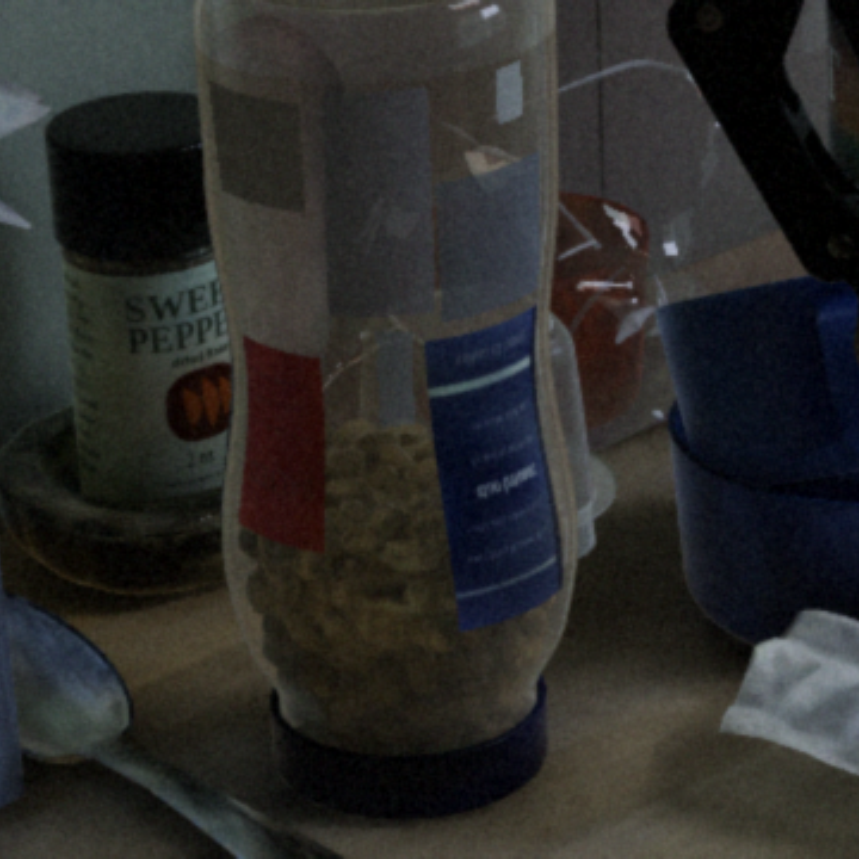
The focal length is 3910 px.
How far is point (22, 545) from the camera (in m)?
1.036
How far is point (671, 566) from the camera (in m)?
1.024
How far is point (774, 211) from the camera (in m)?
0.700
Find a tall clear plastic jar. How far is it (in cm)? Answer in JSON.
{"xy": [354, 483], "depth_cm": 86.8}
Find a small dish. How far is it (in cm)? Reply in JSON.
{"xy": [39, 473], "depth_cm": 103.7}
